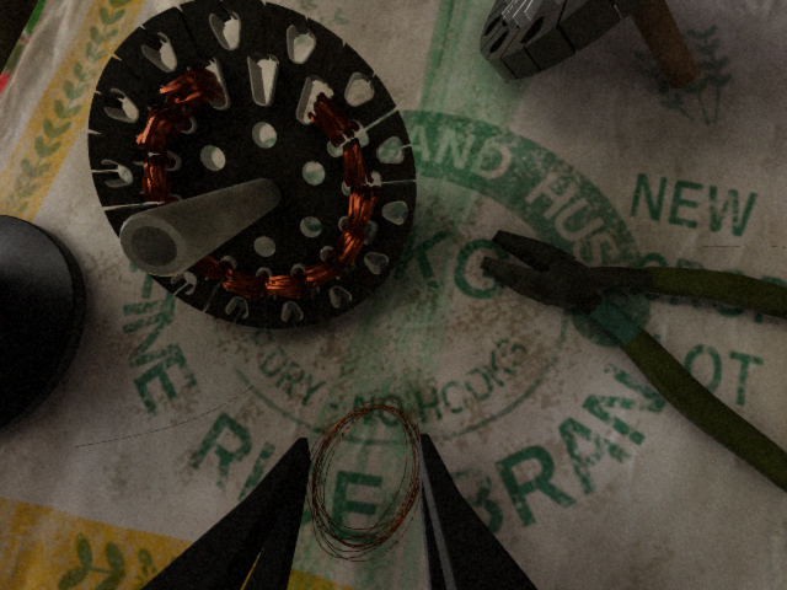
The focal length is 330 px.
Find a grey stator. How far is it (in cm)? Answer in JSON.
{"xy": [512, 31], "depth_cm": 15.5}
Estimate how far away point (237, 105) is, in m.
0.118
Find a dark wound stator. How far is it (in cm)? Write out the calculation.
Location: (263, 189)
Endpoints: (90, 164), (414, 164)
Apparent size = 414 - 90 = 324 px
Real size ≈ 12.2 cm
Depth = focal length × real size / apparent size = 330 × 12.2 / 324 = 12.4 cm
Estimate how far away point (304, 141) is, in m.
0.125
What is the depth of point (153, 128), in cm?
11.1
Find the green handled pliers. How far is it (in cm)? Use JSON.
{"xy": [665, 376], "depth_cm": 14.4}
